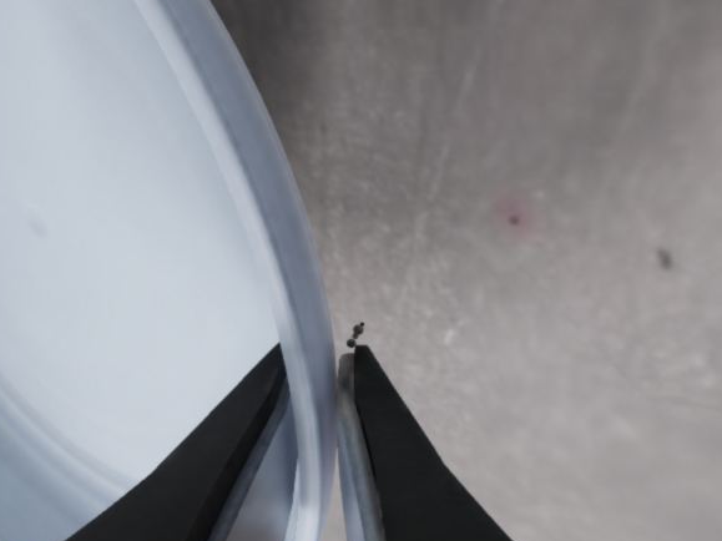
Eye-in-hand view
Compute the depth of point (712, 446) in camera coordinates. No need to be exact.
Roughly 19 centimeters from the viewpoint.
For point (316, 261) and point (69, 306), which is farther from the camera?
Point (69, 306) is farther.
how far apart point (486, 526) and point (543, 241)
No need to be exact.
It's about 12 centimeters.
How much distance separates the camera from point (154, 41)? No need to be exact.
The camera is 13 centimeters from point (154, 41).
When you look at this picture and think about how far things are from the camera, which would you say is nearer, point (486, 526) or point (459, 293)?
Point (486, 526) sits closer.
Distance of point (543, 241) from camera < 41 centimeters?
Yes
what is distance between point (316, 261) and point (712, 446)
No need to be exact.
13 centimeters
